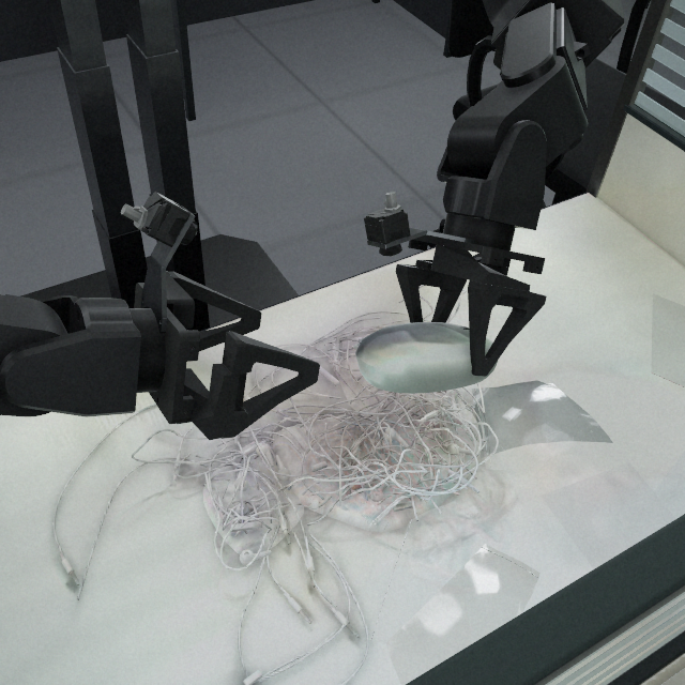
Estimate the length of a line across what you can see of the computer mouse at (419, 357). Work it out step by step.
Actual span ≈ 8.9 cm
Endpoints: (357, 362), (469, 354)
Apparent span = √((469 − 357)² + (362 − 354)²) = 112 px
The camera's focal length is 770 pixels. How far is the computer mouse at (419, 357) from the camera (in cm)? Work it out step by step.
Depth = focal length × actual span ÷ apparent span = 770 × 8.9 ÷ 112 = 61.2 cm
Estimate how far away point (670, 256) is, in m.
0.970
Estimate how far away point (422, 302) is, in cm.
88.9
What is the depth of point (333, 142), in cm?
244.8
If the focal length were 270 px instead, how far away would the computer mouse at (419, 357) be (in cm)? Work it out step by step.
Depth = focal length × actual span ÷ apparent span = 270 × 8.9 ÷ 112 = 21.5 cm
